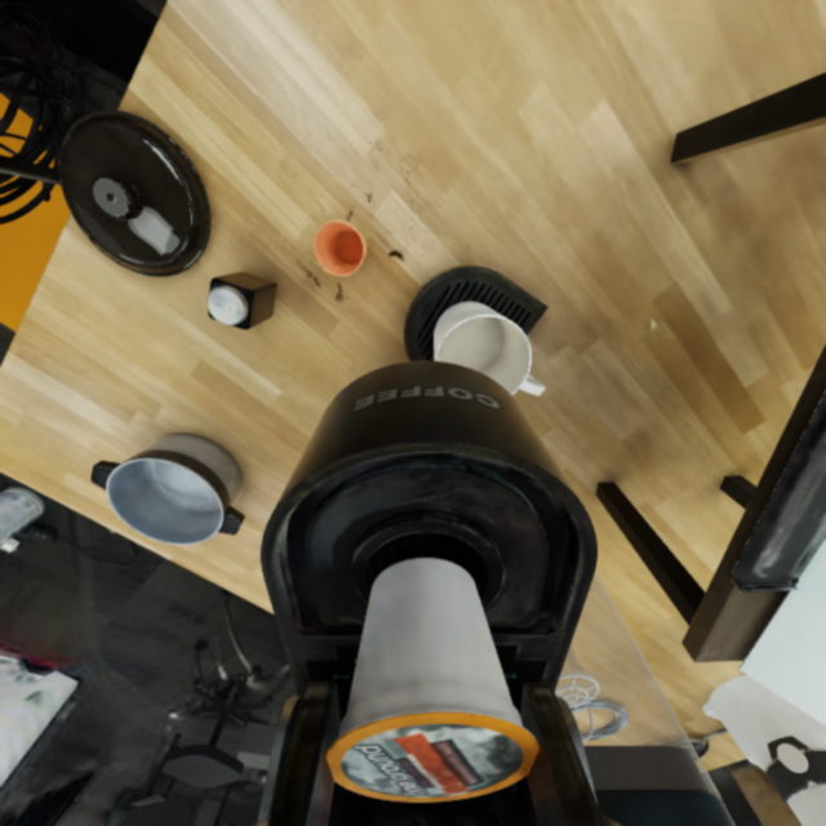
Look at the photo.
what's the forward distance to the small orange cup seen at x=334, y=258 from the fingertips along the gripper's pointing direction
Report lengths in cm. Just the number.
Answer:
27
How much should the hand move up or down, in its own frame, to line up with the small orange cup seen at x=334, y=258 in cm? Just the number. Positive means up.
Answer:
+15
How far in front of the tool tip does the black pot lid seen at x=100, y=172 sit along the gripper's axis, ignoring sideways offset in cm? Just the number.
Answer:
26
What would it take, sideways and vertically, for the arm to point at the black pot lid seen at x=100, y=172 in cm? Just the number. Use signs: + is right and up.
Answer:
(-26, +21)
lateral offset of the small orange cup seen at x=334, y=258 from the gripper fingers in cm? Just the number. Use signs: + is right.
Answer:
-8
